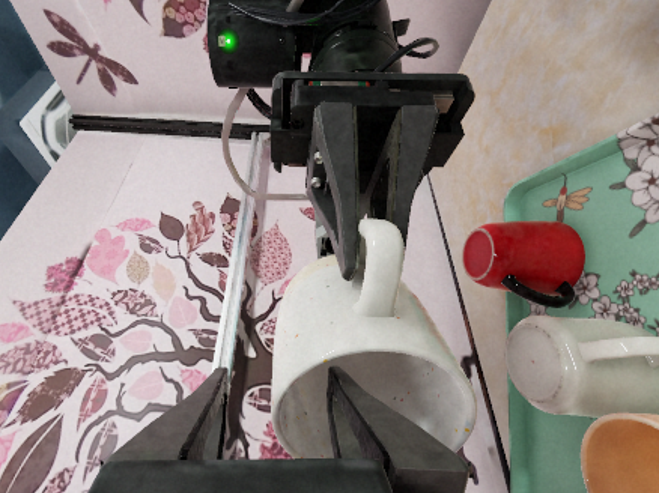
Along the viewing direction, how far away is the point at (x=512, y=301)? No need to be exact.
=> It's about 19 inches away.
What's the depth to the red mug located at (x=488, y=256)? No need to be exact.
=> 16 inches.
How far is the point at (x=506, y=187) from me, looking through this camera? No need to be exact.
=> That's 21 inches.
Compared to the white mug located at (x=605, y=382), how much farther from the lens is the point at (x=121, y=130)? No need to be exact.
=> The gap is 19 inches.
